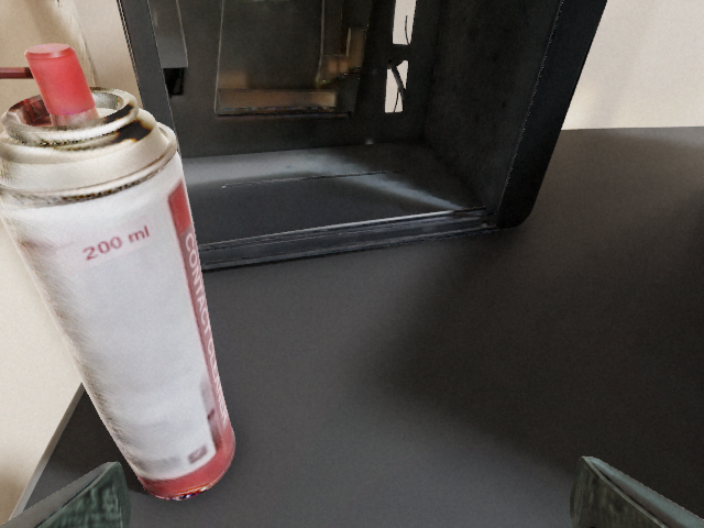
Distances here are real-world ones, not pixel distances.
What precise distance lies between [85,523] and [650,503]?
0.092 meters

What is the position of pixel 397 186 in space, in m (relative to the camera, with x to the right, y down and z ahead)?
(0.041, -0.070, 0.418)

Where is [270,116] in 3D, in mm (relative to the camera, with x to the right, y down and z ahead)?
(-77, -140, 435)

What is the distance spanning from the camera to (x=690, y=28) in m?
0.528

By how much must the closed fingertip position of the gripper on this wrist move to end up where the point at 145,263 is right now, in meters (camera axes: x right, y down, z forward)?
(-0.059, -0.045, 0.042)

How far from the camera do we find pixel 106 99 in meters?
0.135

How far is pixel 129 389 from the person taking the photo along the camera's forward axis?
0.516 ft

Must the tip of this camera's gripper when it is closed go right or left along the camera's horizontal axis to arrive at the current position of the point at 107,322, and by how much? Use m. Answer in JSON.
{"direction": "left", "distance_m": 0.072}

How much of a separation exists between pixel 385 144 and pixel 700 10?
0.391 m

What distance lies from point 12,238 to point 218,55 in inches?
12.39

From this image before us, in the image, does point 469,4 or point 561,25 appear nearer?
point 561,25

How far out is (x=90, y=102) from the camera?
0.402 feet

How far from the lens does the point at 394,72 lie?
1.453ft

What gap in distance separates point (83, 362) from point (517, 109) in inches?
12.43

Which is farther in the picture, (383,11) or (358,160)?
(358,160)

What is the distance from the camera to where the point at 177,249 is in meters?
0.143

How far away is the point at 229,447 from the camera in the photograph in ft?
0.728

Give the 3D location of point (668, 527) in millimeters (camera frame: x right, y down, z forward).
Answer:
(46, 38, 67)

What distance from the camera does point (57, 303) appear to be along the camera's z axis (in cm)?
13.3

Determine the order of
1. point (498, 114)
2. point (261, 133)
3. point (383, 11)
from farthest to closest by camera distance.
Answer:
1. point (261, 133)
2. point (383, 11)
3. point (498, 114)

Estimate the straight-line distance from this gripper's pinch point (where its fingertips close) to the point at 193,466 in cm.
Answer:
13.6

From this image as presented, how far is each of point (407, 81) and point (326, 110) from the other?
88 millimetres

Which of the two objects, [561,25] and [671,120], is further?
[671,120]

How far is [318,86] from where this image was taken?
416mm

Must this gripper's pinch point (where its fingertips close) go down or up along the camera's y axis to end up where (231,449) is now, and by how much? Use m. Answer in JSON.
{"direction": "down", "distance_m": 0.046}

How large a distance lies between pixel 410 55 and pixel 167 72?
0.219m

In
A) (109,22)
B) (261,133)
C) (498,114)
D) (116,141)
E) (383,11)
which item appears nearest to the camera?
(116,141)
